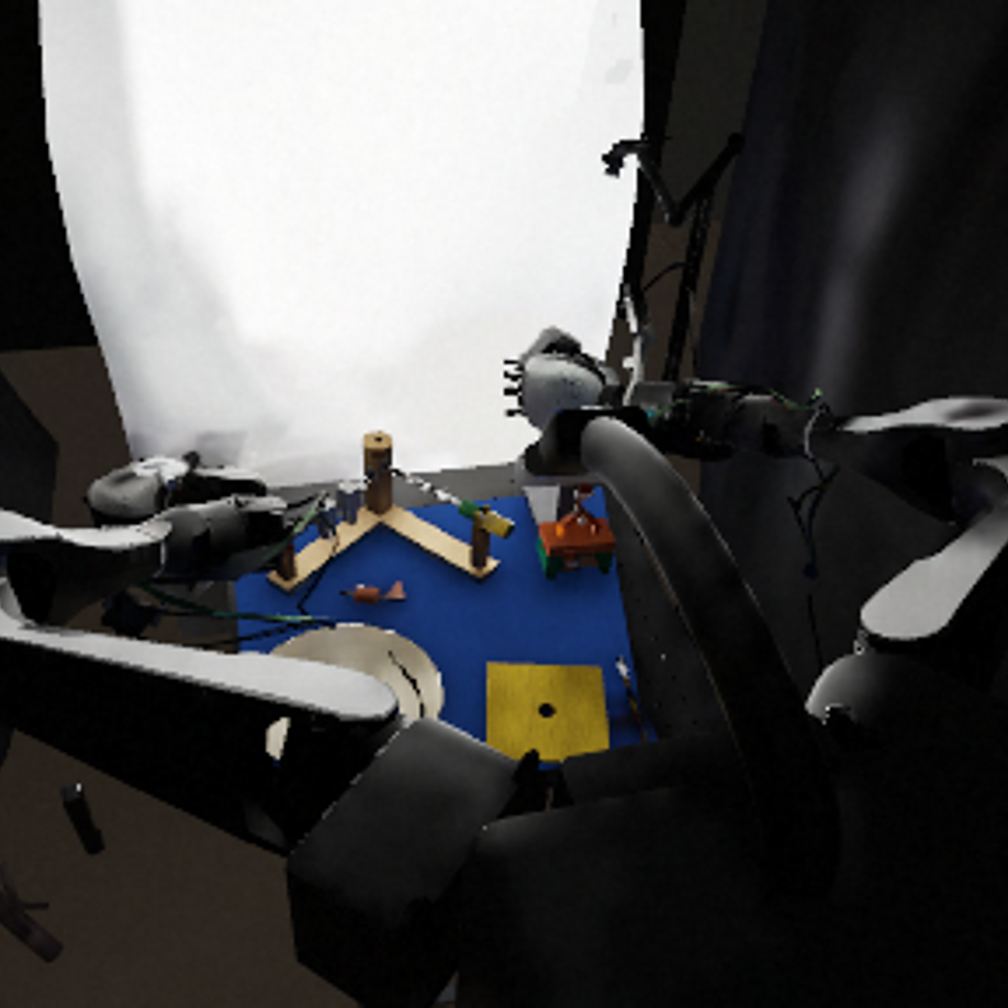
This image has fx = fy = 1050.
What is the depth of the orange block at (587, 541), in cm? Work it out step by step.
Real size ≈ 9.4 cm
Edge pixels: (536, 547), (615, 539)
Size in pixels = √((615 - 536)² + (547 - 539)²) = 79 px
Depth = focal length × real size / size in pixels = 1050 × 9.4 / 79 = 124.9 cm
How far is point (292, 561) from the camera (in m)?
1.18
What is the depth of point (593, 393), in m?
1.10
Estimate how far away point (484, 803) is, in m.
0.51
